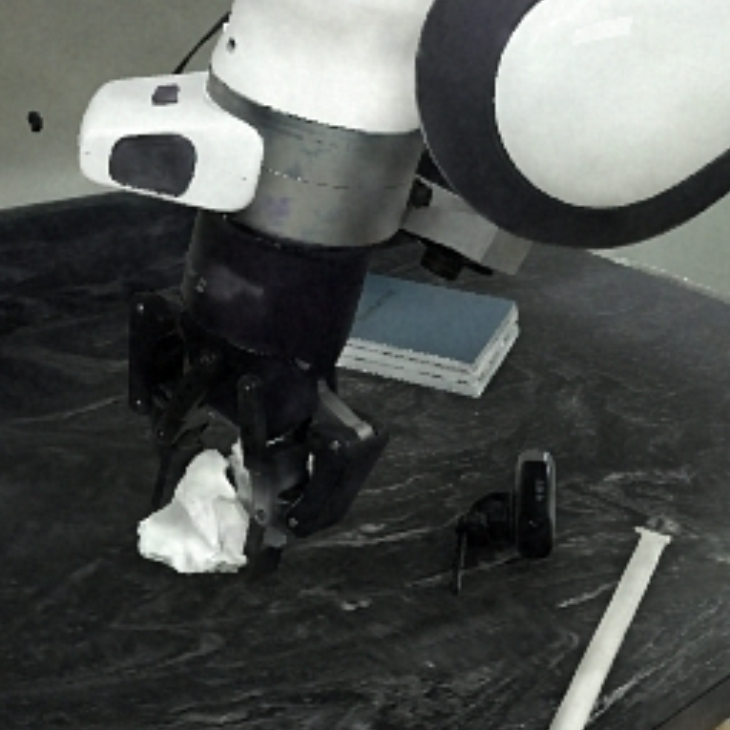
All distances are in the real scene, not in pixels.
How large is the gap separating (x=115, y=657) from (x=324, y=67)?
0.34m

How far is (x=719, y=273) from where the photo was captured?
180.6 centimetres

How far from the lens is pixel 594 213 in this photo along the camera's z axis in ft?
1.15

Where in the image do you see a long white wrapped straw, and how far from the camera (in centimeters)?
(616, 628), 66.5 centimeters

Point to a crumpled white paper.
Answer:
[207,519]

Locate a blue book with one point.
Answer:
(439, 344)

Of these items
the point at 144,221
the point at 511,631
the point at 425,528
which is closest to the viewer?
the point at 511,631

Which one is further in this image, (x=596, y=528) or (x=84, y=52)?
(x=84, y=52)

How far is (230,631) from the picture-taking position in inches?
25.47

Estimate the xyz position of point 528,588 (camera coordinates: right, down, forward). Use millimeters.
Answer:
(96, 132, 713)

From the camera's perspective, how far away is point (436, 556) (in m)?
0.73

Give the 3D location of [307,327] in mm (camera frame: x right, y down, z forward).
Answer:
(-23, -15, 484)

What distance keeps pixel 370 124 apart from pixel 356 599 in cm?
33.2

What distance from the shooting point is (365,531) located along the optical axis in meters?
0.75

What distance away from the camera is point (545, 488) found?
2.461ft

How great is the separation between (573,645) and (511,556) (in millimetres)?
88

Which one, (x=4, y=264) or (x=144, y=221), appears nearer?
(x=4, y=264)

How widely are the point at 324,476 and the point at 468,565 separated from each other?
0.835 feet

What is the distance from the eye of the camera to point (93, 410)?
0.86 m

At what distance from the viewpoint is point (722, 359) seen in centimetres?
106.3
